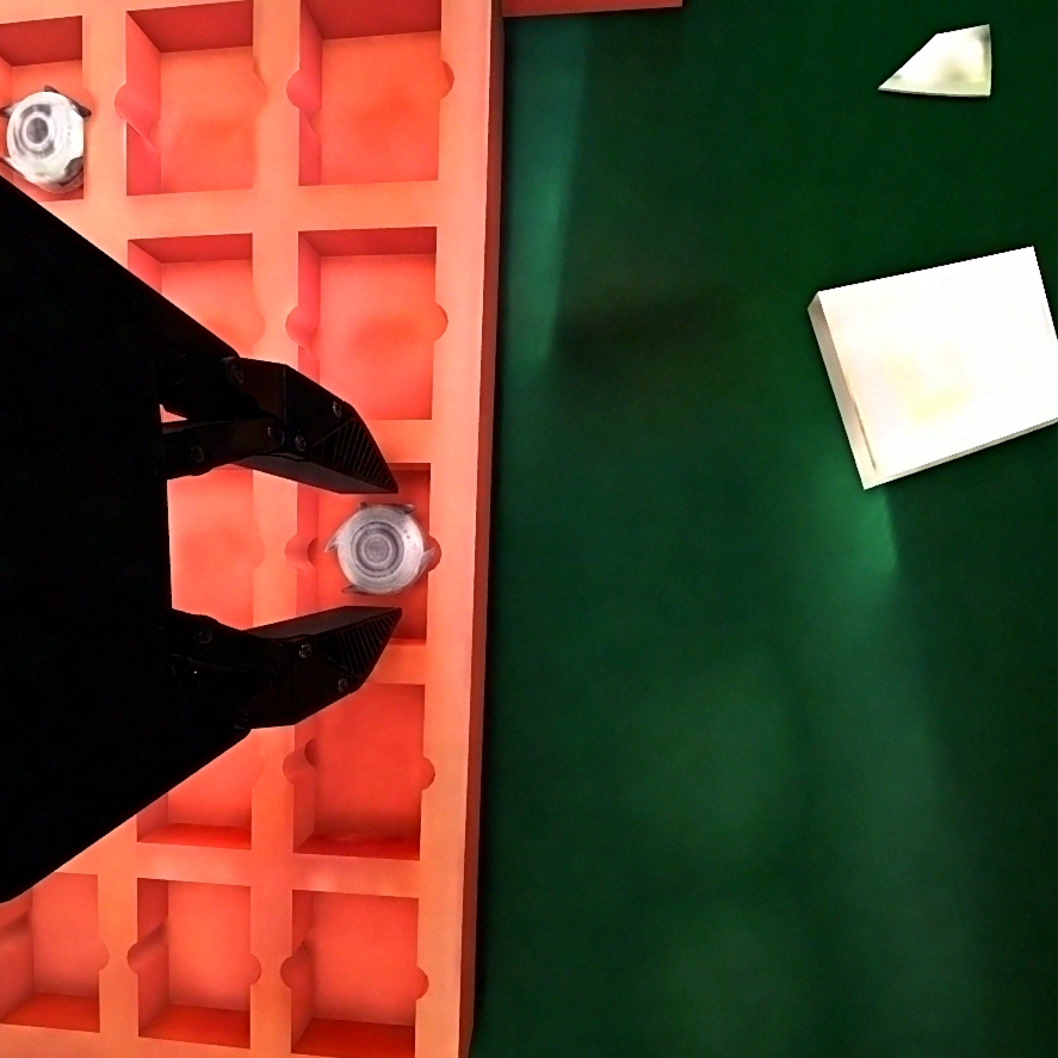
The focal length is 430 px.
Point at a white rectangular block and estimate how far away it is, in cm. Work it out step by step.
Position in the image: (913, 352)
Opposite edges: (917, 270), (975, 451)
Size in pixels = sqrt((975 - 917)^2 + (451 - 270)^2) = 190 px
Actual size: about 8.3 cm
Distance = focal length * actual size / size in pixels = 430 * 8.3 / 190 = 18.8 cm
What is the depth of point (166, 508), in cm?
7.0
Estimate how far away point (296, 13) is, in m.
0.18
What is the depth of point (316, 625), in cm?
14.6
